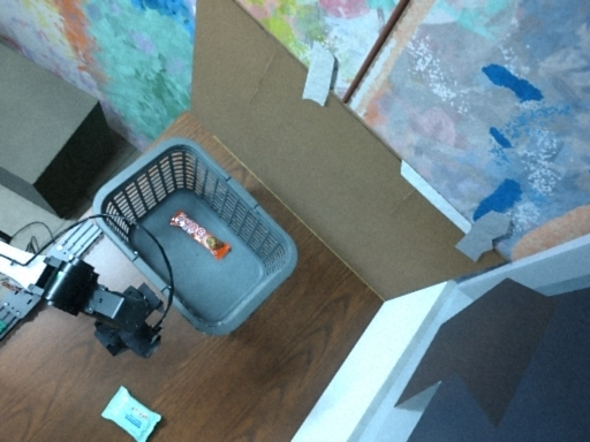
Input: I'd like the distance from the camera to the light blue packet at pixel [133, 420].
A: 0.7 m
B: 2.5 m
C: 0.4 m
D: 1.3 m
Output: D: 1.3 m
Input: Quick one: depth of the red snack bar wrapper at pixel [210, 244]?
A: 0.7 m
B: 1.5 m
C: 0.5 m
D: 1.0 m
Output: B: 1.5 m
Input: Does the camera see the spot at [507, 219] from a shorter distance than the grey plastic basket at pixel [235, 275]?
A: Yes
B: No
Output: A: Yes
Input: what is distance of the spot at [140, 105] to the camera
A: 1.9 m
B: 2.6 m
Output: A: 1.9 m
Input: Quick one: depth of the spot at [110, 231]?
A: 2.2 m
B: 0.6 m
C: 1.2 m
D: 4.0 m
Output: C: 1.2 m
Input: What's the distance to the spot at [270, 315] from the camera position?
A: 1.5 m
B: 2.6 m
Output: A: 1.5 m
